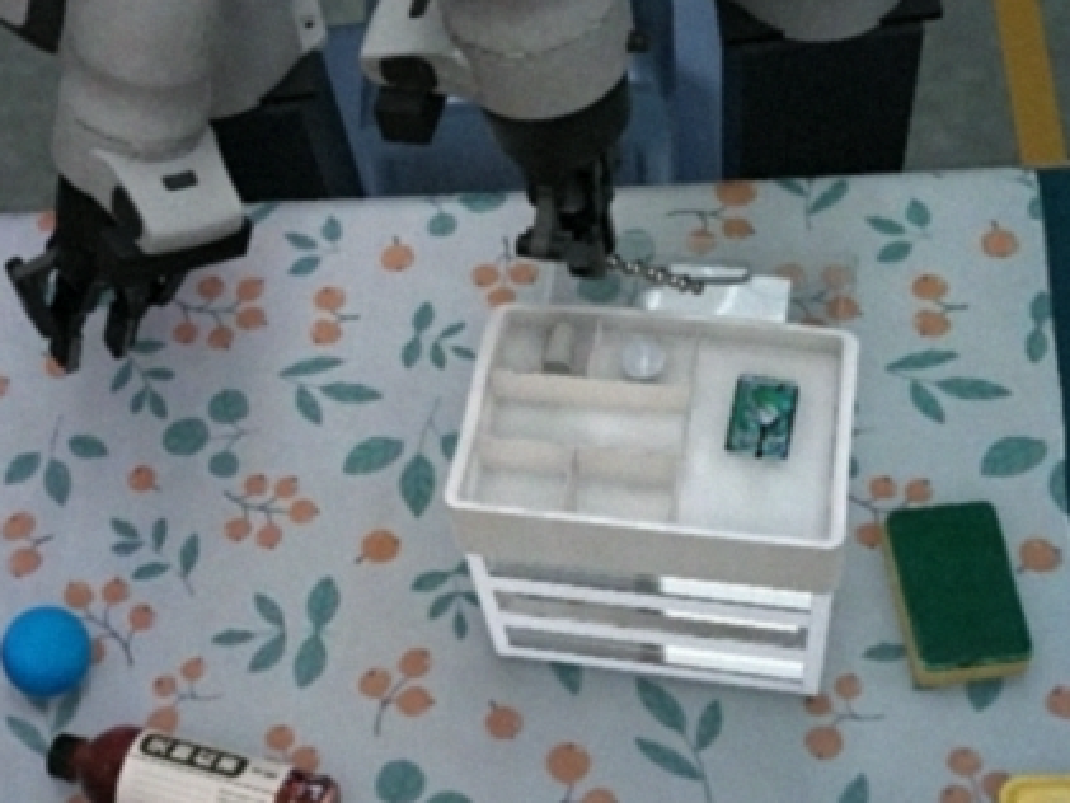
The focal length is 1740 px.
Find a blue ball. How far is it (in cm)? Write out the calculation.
Pixel: (57, 667)
Edge pixels: (0, 651), (91, 651)
Span in the image = 91 - 0 = 91 px
Real span ≈ 6.2 cm
Distance = focal length · real span / span in the image = 1740 · 6.2 / 91 = 118.5 cm
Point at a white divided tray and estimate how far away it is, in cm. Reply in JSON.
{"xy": [504, 456], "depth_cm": 102.2}
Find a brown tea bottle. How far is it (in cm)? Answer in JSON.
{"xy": [113, 786], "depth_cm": 112.9}
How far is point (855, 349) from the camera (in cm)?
99.9
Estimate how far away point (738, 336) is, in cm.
104.0
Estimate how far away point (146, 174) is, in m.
0.99
